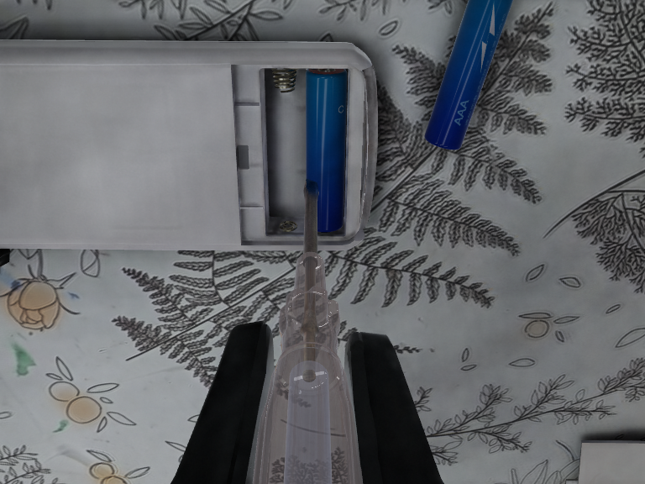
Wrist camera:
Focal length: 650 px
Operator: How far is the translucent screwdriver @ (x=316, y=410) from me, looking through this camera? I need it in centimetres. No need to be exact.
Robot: 8 cm
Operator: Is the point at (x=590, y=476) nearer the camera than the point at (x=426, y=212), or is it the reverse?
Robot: The point at (x=426, y=212)
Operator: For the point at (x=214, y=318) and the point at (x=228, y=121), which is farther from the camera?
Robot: The point at (x=214, y=318)
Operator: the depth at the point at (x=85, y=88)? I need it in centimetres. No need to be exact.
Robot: 16 cm
